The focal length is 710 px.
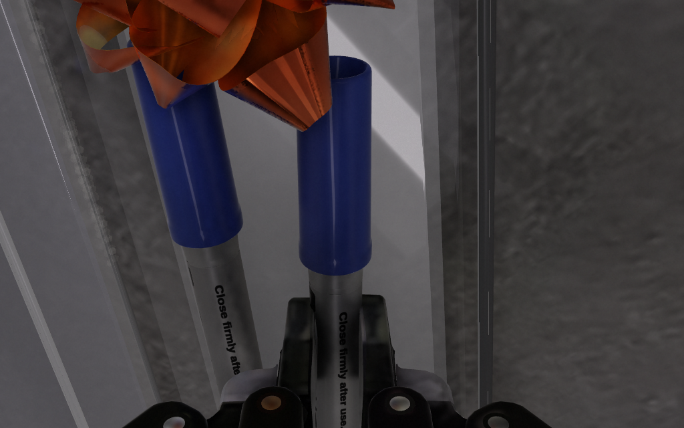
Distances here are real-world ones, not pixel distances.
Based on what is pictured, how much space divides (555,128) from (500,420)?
0.071m

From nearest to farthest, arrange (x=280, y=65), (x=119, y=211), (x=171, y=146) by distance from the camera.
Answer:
(x=280, y=65)
(x=171, y=146)
(x=119, y=211)

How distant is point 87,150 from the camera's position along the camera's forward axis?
7.07 inches

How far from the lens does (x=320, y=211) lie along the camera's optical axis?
15.3 cm

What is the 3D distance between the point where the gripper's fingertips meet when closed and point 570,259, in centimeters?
6.3

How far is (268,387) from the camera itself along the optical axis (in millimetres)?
142

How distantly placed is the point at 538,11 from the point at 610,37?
0.017 m

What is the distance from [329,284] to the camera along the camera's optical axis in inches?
6.48

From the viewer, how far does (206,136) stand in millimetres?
149

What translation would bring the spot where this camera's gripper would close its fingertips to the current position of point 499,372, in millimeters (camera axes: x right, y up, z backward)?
(47, -17, -24)

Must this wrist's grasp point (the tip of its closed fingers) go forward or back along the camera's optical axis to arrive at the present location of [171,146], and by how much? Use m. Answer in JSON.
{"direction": "back", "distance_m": 0.037}

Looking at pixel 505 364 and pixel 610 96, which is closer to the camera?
pixel 610 96

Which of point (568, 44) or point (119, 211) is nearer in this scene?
point (568, 44)

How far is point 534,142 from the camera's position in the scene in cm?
16.8

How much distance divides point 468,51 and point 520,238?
0.052 meters

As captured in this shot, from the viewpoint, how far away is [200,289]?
170 mm

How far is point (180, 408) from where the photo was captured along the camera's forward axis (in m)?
0.137

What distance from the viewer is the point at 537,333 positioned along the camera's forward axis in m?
0.198

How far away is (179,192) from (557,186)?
0.091 meters

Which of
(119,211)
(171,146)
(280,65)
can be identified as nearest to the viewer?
(280,65)

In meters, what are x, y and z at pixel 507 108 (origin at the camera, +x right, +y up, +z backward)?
(0.039, 0.024, -0.164)

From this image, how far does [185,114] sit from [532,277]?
10.2 centimetres

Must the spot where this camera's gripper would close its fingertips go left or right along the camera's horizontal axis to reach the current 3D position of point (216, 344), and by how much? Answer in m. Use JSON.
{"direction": "left", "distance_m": 0.031}

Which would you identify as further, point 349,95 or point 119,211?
point 119,211

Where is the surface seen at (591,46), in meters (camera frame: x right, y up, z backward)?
(0.055, 0.037, -0.156)

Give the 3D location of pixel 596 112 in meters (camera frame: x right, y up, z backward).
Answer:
(0.059, 0.024, -0.164)

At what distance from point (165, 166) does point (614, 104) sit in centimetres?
10.2
